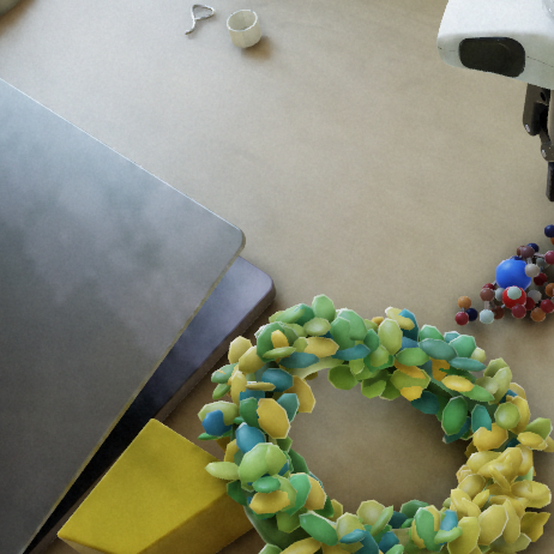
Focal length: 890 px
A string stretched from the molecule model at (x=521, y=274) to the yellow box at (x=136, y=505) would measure 10.5 inches.
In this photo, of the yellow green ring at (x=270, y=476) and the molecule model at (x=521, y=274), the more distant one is the molecule model.
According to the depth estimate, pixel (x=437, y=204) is 24.2 inches from the camera.
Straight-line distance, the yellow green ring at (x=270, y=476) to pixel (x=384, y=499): 3.7 inches.
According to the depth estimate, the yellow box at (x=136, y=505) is 18.5 inches from the camera.
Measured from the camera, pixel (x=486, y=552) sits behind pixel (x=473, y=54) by 3.0 inches.
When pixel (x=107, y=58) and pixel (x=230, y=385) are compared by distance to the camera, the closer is pixel (x=230, y=385).
